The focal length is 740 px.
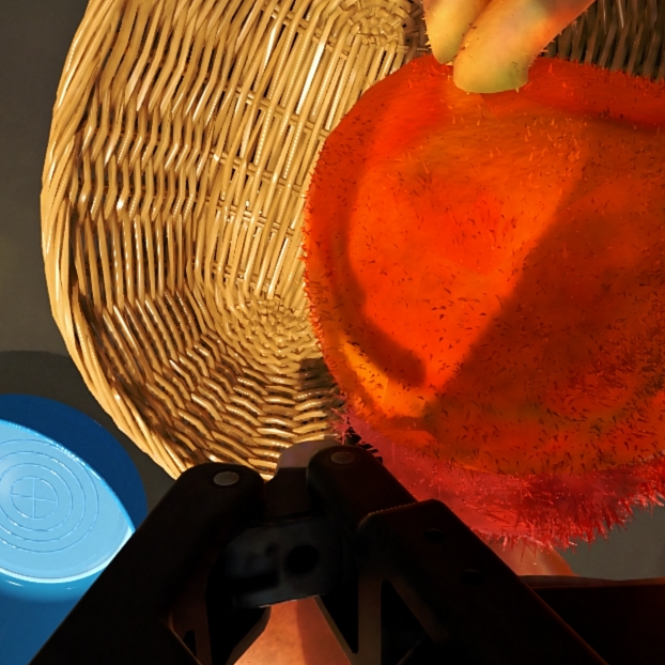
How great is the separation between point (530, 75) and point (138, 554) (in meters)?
0.098

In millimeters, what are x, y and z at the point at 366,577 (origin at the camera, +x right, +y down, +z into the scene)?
(5, 33, 100)

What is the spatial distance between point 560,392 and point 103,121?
16.7 cm

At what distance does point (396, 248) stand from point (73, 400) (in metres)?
0.224

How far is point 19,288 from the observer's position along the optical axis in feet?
0.937

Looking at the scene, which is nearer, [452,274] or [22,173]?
[452,274]

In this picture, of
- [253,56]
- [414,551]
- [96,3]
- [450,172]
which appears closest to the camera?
[414,551]

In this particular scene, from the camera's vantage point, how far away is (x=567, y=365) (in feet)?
0.335

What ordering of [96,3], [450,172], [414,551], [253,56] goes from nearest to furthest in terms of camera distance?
1. [414,551]
2. [450,172]
3. [96,3]
4. [253,56]

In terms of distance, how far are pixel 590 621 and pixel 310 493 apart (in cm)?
4.8

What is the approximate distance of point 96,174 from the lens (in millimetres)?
224

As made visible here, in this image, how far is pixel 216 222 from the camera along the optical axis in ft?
0.883

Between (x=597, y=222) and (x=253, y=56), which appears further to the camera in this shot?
(x=253, y=56)

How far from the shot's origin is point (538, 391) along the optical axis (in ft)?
0.341

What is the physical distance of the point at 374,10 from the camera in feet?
0.794

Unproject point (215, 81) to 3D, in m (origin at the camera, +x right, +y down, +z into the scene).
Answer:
(-0.039, -0.083, 0.244)

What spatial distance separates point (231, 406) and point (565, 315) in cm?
18.7

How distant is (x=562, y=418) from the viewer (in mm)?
108

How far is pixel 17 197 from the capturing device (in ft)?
0.899

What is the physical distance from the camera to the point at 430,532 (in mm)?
93

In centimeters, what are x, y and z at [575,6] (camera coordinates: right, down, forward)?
(4.1, -5.4, 12.3)

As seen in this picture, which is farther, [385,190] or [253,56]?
[253,56]

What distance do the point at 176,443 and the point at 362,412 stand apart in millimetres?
140
